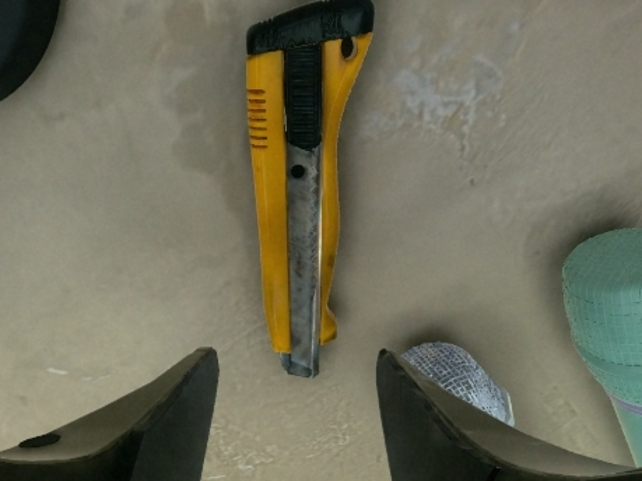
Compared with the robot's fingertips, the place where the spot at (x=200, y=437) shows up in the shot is lower.
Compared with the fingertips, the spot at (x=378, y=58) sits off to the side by 3 centimetres to the right.
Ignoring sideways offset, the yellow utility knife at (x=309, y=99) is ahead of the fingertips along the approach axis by 6 centimetres.
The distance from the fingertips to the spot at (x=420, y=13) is 12 centimetres.
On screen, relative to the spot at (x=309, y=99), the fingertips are lower.
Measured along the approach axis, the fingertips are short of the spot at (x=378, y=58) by 8 centimetres.
